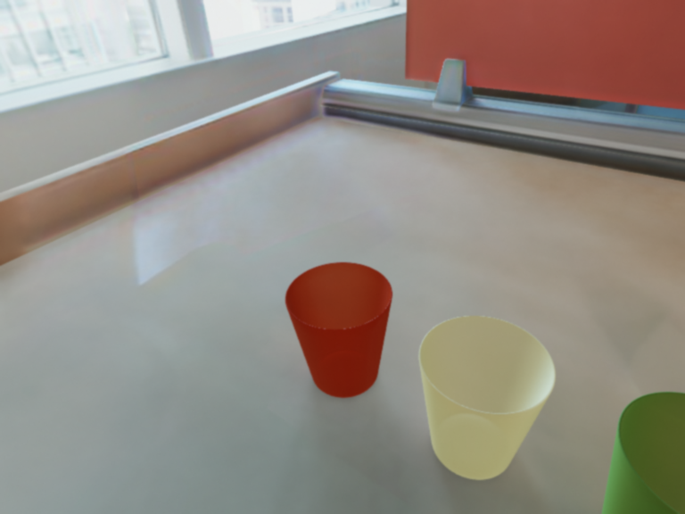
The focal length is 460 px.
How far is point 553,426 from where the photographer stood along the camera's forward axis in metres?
0.321

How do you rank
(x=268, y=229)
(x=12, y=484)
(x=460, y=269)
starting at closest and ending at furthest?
(x=12, y=484)
(x=460, y=269)
(x=268, y=229)

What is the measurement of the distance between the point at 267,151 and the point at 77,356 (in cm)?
48.1

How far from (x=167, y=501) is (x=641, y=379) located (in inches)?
13.82

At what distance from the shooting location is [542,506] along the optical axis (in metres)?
0.276

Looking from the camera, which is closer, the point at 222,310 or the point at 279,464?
the point at 279,464

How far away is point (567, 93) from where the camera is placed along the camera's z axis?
0.688 meters

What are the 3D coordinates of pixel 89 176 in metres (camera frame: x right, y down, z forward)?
(-0.335, -0.107, 0.604)

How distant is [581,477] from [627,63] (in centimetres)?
58.0

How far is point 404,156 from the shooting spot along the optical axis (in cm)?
73.4

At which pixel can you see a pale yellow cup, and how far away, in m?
[489, 356], 0.308 m

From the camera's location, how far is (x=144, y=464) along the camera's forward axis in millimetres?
315

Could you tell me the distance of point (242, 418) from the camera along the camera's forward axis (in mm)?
341

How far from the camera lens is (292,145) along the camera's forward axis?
80.3cm

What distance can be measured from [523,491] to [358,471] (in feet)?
0.340

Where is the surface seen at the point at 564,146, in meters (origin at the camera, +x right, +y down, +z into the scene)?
(0.336, -0.167, 0.693)

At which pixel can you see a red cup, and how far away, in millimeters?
(336,294), 369 millimeters

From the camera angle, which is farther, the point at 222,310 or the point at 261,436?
the point at 222,310

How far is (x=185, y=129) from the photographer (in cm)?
70.4
